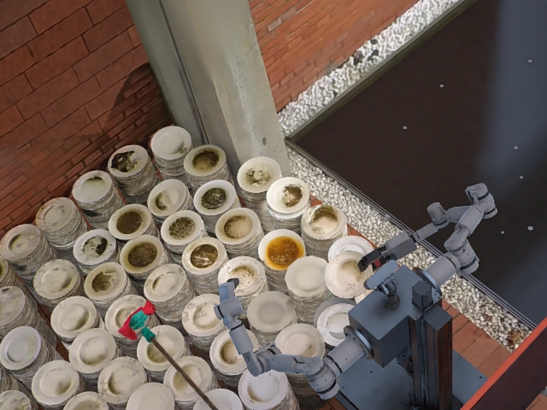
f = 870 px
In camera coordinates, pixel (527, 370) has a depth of 3.6m.
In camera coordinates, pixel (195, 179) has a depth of 4.8m.
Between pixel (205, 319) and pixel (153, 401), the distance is 0.5m.
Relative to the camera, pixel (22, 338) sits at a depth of 4.4m.
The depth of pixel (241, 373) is 4.1m.
